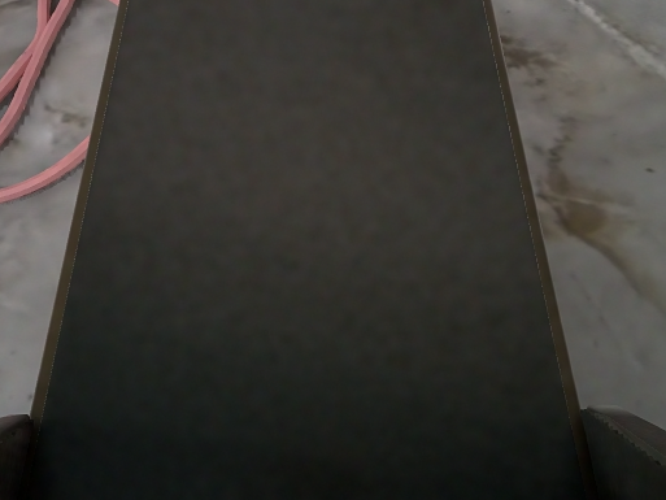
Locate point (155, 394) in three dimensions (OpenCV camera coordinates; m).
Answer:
(-0.025, 0.020, 0.087)

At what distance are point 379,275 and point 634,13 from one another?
17.7cm

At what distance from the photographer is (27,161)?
0.189m

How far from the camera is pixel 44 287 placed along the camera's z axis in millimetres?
171

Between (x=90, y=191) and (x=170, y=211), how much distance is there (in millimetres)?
14

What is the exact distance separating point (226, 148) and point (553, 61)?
142 millimetres

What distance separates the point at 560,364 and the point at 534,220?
2.4 centimetres

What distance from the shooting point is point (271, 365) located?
9.0cm

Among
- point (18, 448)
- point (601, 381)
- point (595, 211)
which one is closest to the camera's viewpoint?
point (18, 448)

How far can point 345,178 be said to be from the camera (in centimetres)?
10.6

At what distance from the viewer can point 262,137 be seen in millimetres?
110

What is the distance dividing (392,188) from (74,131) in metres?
0.129

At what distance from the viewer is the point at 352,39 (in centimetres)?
12.2

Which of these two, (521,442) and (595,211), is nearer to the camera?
(521,442)

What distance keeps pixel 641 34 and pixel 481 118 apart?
137 millimetres

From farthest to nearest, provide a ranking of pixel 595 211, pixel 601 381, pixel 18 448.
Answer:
1. pixel 595 211
2. pixel 601 381
3. pixel 18 448

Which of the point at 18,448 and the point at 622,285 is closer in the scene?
the point at 18,448

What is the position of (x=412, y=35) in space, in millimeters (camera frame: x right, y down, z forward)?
(15, -42, 123)

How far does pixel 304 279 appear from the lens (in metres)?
0.096

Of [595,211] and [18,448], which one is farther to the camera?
[595,211]

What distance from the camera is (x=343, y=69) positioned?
0.389 ft

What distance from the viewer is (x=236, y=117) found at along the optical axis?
0.112 meters

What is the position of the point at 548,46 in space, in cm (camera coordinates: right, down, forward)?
(7.1, -6.8, 21.2)
